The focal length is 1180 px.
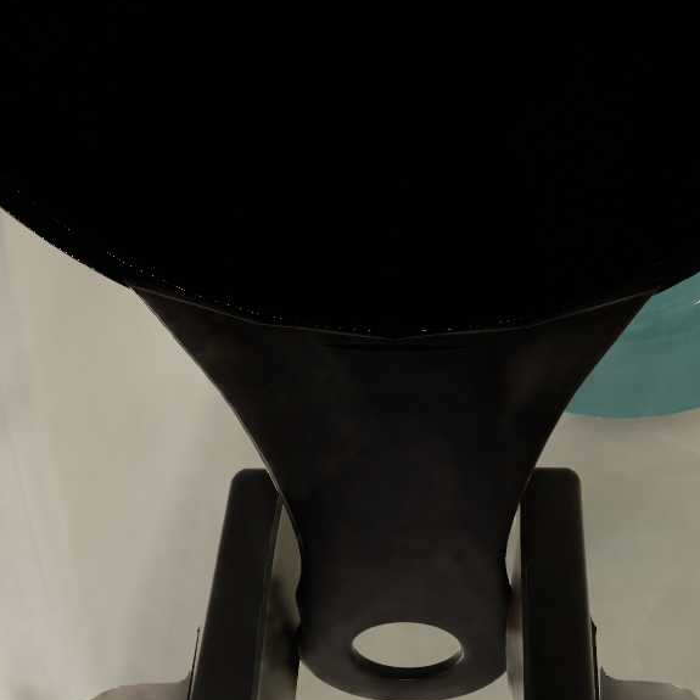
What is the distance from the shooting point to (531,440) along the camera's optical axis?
107 mm

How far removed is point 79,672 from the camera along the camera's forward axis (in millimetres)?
322

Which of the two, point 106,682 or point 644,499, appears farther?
point 644,499

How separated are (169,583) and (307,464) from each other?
295 millimetres

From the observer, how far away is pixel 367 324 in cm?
9.9

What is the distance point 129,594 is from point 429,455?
27.2 cm

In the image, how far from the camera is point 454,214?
0.109 metres

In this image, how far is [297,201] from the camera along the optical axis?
0.110 m

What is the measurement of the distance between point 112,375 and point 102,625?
73mm

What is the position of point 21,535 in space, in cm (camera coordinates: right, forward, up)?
(-7.5, 27.6, -4.3)

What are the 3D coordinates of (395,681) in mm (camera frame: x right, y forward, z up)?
(5, 141, -40)

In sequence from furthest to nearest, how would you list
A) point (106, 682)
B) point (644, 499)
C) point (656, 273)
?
1. point (644, 499)
2. point (106, 682)
3. point (656, 273)

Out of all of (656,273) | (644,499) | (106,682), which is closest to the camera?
(656,273)

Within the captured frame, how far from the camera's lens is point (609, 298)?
9.5 cm

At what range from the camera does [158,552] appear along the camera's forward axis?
0.388 m

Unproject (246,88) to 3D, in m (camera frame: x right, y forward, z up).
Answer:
(-0.010, 0.120, 0.026)

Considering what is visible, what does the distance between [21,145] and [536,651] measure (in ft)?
0.210

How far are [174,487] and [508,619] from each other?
285mm

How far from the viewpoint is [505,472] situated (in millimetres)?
111

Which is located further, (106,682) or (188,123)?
(106,682)

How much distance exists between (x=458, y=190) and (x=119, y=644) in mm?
278

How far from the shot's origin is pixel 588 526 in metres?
0.451

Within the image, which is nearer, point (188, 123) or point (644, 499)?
point (188, 123)
